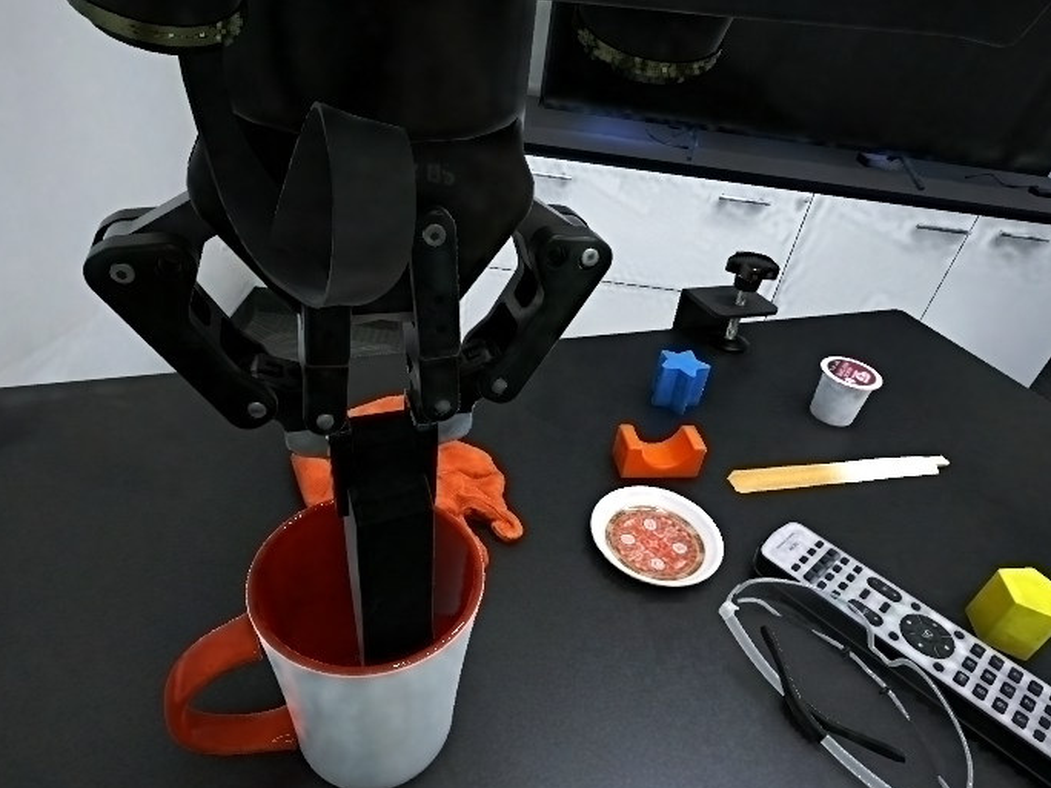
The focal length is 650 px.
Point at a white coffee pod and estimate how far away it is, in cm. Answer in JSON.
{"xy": [838, 389], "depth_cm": 55.2}
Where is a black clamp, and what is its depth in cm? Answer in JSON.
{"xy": [707, 300], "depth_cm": 64.5}
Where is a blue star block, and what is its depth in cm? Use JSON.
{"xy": [676, 383], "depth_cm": 55.1}
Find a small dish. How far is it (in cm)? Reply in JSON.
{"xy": [679, 555], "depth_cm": 42.4}
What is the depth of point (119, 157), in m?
1.343
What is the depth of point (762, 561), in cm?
41.0
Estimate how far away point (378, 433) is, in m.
0.231
